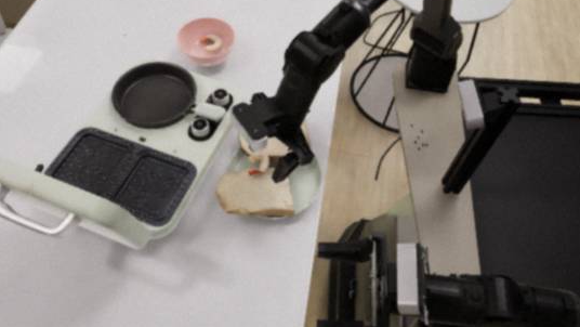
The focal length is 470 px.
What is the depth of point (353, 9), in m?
0.66
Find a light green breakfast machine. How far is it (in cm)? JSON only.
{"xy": [118, 164], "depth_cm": 85.7}
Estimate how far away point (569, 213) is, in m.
0.94
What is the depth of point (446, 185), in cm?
90.8
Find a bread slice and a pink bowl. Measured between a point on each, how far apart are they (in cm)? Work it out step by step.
Bread slice: pixel (273, 199), depth ≈ 84.4 cm
Pink bowl: pixel (186, 42), depth ≈ 108.9 cm
Difference across the image ≈ 39.0 cm
Depth difference = 108.9 − 84.4 = 24.5 cm
Distance = √(difference across the image² + depth difference²) = √(39.0² + 24.5²) = 46.1 cm
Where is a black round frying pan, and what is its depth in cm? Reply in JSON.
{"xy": [150, 89], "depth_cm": 97.1}
